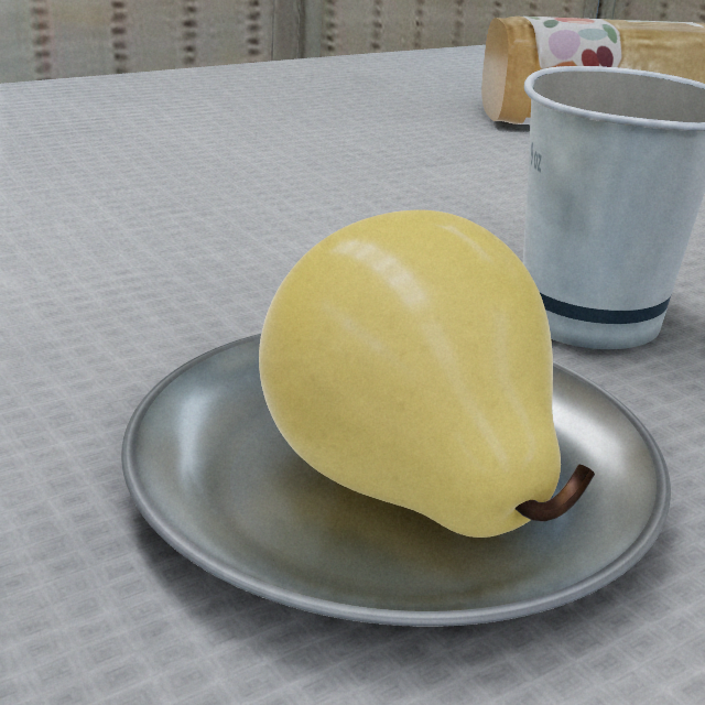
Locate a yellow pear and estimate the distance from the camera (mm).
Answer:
(408, 334), 233 mm

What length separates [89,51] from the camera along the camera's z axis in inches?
31.82

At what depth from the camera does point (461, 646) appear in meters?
0.227

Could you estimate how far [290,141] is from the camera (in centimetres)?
57.0

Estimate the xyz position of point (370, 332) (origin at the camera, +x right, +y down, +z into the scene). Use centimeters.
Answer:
(0.4, -0.5, 23.4)

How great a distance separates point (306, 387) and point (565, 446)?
3.54 inches

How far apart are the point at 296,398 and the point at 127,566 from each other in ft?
0.186

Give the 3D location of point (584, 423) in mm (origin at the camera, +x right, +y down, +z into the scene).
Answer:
(67, 21, 298)

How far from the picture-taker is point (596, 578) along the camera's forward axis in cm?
22.5

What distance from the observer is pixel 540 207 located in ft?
1.136

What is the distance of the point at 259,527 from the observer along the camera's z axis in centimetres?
25.7

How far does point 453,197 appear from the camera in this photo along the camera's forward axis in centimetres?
50.0

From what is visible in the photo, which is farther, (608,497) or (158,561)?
(608,497)

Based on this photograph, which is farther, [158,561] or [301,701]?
[158,561]

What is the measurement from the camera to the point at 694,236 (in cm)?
47.0

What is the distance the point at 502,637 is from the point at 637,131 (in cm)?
16.3

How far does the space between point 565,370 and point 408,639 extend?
0.374 feet

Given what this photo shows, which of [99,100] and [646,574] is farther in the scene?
[99,100]
